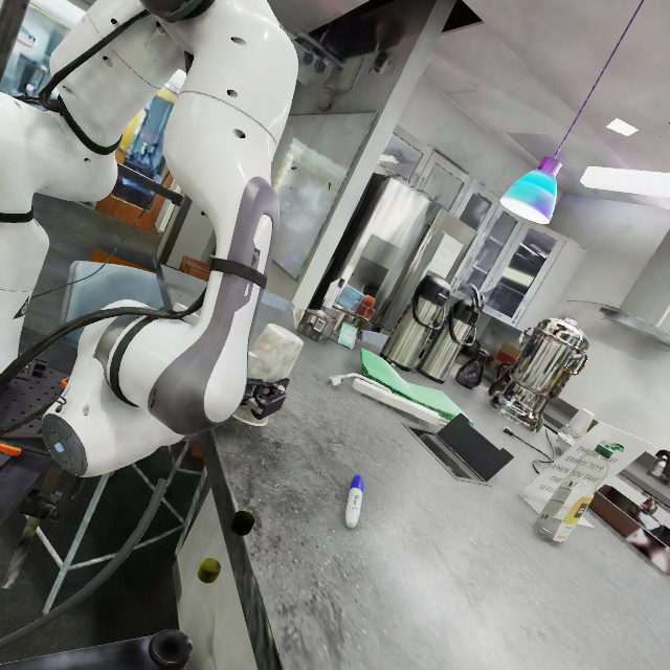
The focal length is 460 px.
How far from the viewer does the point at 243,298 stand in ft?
1.459

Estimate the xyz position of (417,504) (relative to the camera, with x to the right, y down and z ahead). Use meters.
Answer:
(0.144, 0.297, 0.815)

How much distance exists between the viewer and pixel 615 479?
1.795 m

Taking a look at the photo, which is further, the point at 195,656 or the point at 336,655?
the point at 195,656

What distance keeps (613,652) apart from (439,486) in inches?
14.23

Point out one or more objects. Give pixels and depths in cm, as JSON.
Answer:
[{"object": "black flap lid", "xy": [453, 430], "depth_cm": 122.5}, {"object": "clear plastic bottle", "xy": [566, 496], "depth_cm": 90.3}, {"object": "coffee urn", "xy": [534, 371], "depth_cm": 187.2}]

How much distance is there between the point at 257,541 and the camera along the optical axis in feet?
1.757

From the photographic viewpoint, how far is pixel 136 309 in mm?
453

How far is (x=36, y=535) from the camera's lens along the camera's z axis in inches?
61.09

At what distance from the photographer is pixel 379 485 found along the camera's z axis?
81.4 centimetres

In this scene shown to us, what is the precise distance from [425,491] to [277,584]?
1.493ft

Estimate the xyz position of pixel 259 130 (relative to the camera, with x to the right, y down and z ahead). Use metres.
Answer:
(-0.075, -0.204, 0.461)

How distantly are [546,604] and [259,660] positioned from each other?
1.610 ft

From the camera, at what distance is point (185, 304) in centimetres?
127.9

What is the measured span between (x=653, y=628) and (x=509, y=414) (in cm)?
112.7

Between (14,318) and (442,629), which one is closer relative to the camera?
(442,629)

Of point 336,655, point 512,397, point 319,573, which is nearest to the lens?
point 336,655

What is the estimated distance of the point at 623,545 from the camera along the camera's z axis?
112.4 cm
